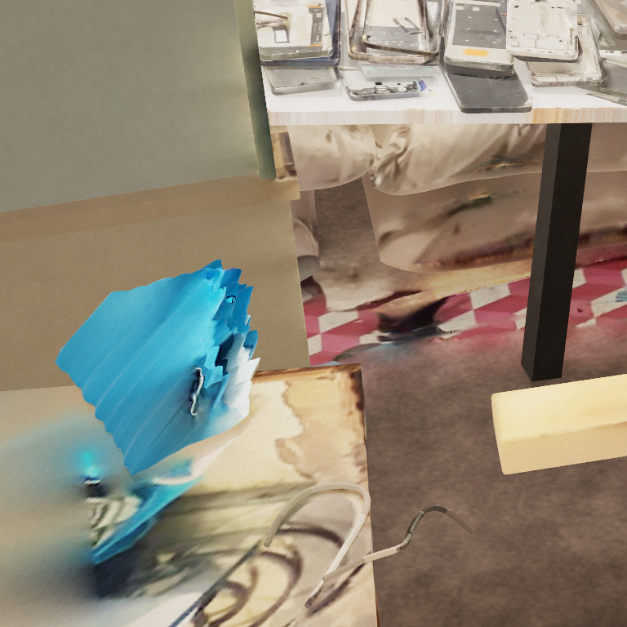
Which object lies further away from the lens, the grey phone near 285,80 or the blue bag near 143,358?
The grey phone
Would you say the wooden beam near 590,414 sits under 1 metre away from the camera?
Nope
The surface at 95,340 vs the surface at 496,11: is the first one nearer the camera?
Yep
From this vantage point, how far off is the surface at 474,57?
~2.49 metres
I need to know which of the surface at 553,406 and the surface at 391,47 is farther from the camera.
The surface at 391,47
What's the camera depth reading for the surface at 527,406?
~2.08 metres
